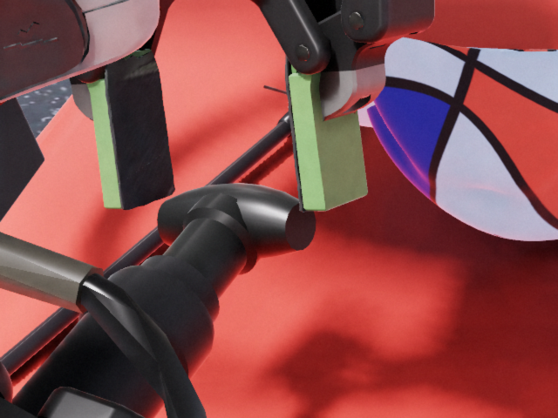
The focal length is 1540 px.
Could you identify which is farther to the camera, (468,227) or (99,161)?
(468,227)

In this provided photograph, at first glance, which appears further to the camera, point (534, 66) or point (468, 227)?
point (468, 227)

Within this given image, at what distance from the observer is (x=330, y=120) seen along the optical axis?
42.2 cm

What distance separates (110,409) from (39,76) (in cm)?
8.6

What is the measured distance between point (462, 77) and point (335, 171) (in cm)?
17.9

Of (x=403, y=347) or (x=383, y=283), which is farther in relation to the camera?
(x=383, y=283)

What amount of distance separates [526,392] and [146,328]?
1.185 feet

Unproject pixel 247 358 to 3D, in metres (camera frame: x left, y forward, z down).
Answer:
(0.012, 0.567, 0.055)

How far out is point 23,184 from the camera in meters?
0.303

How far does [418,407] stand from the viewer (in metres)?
0.545

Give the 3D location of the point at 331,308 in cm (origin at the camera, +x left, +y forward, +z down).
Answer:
(-2.1, 59.8, 3.9)

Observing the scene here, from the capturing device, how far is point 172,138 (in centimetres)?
72.0

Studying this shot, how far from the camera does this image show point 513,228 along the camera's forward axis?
619mm

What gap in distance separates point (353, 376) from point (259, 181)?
150 millimetres

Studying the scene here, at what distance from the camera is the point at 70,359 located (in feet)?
1.293

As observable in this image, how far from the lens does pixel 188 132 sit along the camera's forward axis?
725mm

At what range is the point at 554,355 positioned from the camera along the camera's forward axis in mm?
575
